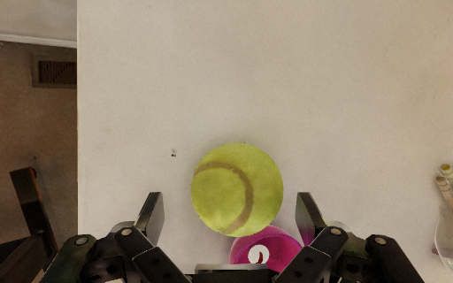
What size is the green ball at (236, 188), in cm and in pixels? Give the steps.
True size: about 6.0 cm
Edge pixels: (203, 155), (270, 222)
Apparent size = sqrt((270 - 203)^2 + (222 - 155)^2) = 95 px
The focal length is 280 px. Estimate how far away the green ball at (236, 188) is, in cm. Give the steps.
Distance = focal length * true size / apparent size = 280 * 6.0 / 95 = 17.7 cm
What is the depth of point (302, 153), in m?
0.23
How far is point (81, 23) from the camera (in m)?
0.19
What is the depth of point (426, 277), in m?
0.28
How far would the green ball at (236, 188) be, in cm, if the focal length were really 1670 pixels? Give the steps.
Distance = focal length * true size / apparent size = 1670 * 6.0 / 95 = 105.5 cm
